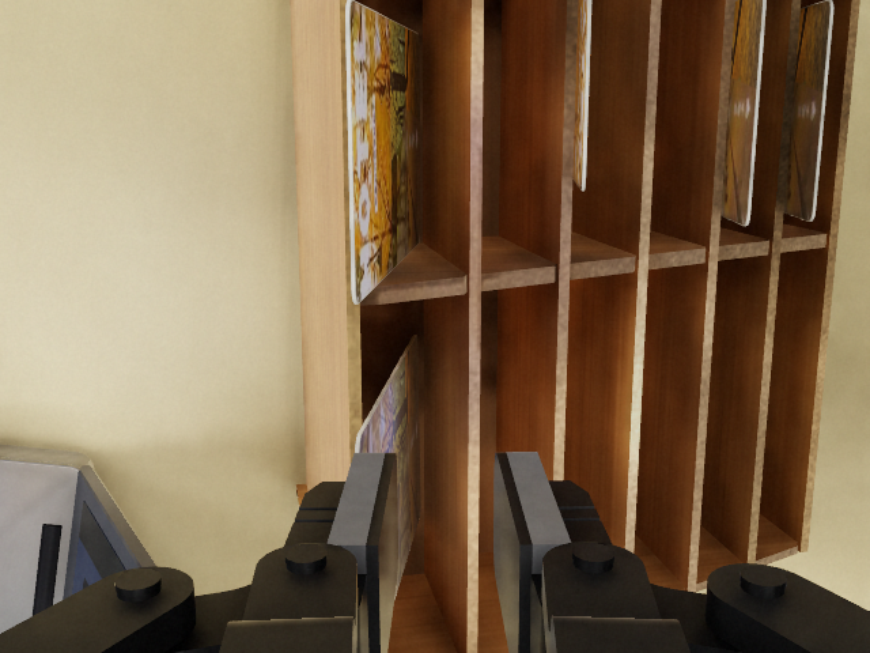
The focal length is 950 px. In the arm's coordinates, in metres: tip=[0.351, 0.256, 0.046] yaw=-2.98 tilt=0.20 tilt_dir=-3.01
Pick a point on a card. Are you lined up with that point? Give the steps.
Card: pixel (381, 199)
Going straight down, the gripper lands at: (386, 408)
Offset right in the picture ≈ 0.000 m
Offset up in the picture ≈ 0.047 m
Picture right, in the arm's axes = (cos(yaw), sin(yaw)) = (cos(-2.98), sin(-2.98)) = (-0.987, -0.161)
Picture up, in the arm's axes = (-sin(yaw), cos(yaw)) = (0.161, -0.987)
Move = offset right × picture right + offset up × picture up = 0.000 × (-0.987, -0.161) + 0.047 × (0.161, -0.987) = (0.008, -0.046) m
Goal = tip + move = (0.351, 0.256) + (0.008, -0.046) = (0.359, 0.210) m
Length of the move = √(0.008² + (-0.046)²) = 0.047 m
Lined up (within 0.02 m)? 0.047 ≥ 0.02, so no
